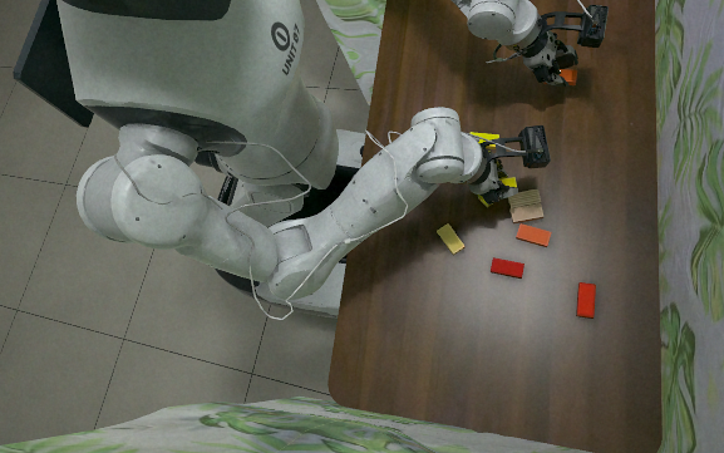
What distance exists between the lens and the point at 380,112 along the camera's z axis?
1.118 metres

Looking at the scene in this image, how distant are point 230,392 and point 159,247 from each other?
4.508ft

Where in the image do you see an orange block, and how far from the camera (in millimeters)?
(531, 236), 938 millimeters

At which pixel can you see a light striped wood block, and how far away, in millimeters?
[525,201], 960 millimeters

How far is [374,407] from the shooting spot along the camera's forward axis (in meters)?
0.944

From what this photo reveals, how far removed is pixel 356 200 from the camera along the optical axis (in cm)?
75.3

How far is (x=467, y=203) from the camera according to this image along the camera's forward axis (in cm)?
100.4

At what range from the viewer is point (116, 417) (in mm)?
1905

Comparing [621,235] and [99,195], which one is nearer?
[99,195]

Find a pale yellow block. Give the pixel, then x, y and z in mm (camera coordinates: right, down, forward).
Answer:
[448,232], at (177, 13, 983)

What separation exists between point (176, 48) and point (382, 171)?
325mm

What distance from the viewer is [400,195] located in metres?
0.719

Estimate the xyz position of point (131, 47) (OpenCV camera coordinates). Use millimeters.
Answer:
(-257, -200, 537)

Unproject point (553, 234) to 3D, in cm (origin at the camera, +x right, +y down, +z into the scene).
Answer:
(37.7, 1.5, 94.2)

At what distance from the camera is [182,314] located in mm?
1951

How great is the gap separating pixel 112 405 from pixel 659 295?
76.35 inches

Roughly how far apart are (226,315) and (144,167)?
1428mm

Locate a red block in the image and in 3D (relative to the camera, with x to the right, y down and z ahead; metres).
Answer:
(508, 266), at (0.285, 0.078, 0.934)

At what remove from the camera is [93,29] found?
20.76 inches

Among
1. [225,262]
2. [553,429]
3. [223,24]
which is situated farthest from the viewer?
[553,429]

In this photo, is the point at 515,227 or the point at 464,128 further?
the point at 464,128
